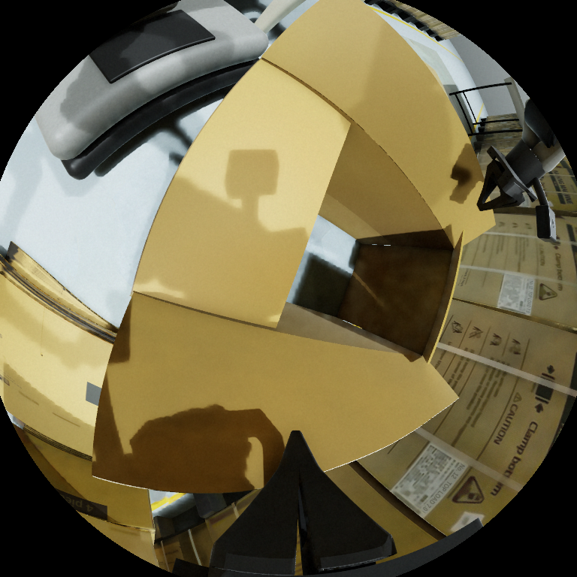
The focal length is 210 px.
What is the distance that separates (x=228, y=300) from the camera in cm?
17.5

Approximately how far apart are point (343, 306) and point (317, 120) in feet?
1.856

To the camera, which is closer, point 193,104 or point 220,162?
point 220,162

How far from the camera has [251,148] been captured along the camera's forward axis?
0.155 metres

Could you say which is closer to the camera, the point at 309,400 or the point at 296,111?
the point at 309,400

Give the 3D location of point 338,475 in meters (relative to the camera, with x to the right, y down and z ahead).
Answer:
(0.136, 0.510, 0.406)

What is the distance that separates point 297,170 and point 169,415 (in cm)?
21.3

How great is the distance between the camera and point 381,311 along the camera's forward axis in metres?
0.544

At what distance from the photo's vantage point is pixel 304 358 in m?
0.183

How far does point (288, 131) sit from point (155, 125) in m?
0.414

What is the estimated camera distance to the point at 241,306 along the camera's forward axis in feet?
0.598

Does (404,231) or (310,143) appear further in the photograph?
(404,231)

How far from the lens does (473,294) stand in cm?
52.2

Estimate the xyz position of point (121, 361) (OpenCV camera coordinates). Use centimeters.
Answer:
(-9.0, 4.0, 8.5)

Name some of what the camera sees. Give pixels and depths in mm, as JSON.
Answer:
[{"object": "brown cardboard box", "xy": [412, 162], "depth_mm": 234}, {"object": "flat carton", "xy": [104, 336], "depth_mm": 337}]

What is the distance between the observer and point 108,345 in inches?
13.21

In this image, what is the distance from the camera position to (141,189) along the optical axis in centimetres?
35.1

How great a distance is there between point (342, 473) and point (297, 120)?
726 mm
